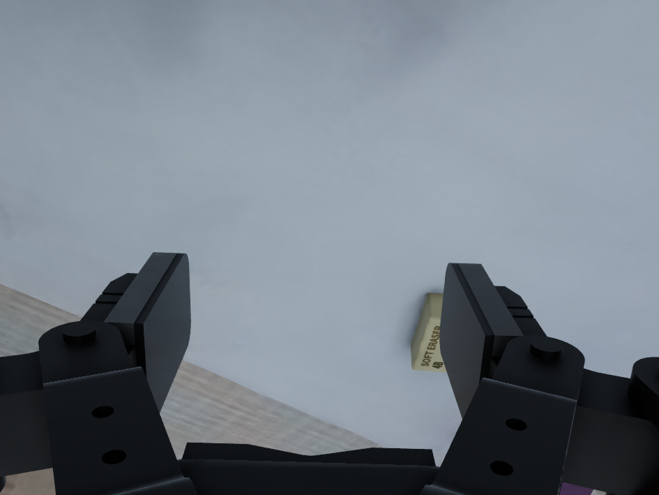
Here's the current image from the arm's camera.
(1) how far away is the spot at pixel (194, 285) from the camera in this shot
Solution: I'd say 304mm.
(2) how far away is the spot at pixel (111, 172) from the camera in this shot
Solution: I'd say 256mm.
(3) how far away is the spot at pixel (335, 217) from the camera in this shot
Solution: I'd say 269mm.
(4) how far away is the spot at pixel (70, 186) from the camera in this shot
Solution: I'd say 262mm.
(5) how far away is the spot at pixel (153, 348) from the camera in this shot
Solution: I'd say 124mm.
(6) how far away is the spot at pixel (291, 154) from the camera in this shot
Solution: I'd say 246mm.
